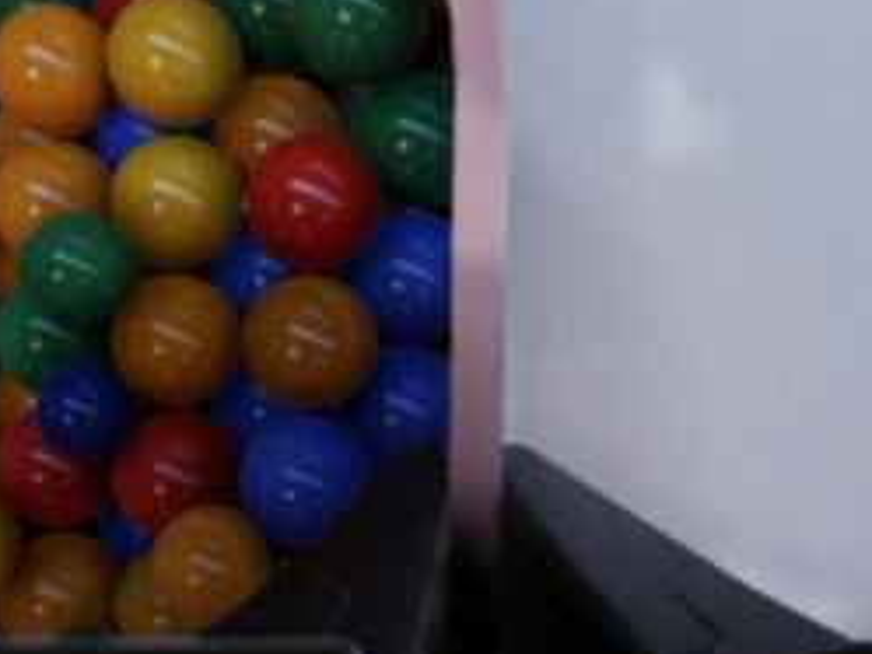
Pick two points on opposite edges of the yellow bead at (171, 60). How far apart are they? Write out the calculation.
True size: about 1.7 cm
Endpoints: (116, 88), (234, 29)
Size in pixels = sqrt((234 - 116)^2 + (88 - 29)^2) = 132 px
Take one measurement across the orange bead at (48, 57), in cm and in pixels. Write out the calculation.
True size: about 1.7 cm
Endpoints: (38, 4), (63, 136)
Size in pixels = sqrt((63 - 38)^2 + (136 - 4)^2) = 134 px
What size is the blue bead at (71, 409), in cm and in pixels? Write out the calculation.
True size: about 1.2 cm
Endpoints: (35, 409), (136, 409)
Size in pixels = 136 - 35 = 101 px
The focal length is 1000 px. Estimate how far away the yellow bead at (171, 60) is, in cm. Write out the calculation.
Distance from the camera = focal length * true size / size in pixels = 1000 * 1.7 / 132 = 12.9 cm
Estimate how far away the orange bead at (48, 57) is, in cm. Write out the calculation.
Distance from the camera = focal length * true size / size in pixels = 1000 * 1.7 / 134 = 12.7 cm
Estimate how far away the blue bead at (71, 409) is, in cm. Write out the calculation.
Distance from the camera = focal length * true size / size in pixels = 1000 * 1.2 / 101 = 11.9 cm
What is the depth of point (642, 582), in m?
0.072
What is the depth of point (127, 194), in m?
0.127
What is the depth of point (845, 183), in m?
0.153
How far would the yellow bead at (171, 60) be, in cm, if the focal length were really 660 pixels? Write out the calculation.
Distance from the camera = focal length * true size / size in pixels = 660 * 1.7 / 132 = 8.5 cm
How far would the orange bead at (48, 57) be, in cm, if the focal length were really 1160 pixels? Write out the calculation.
Distance from the camera = focal length * true size / size in pixels = 1160 * 1.7 / 134 = 14.7 cm
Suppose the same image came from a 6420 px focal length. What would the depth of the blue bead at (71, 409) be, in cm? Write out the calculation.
Distance from the camera = focal length * true size / size in pixels = 6420 * 1.2 / 101 = 76.3 cm
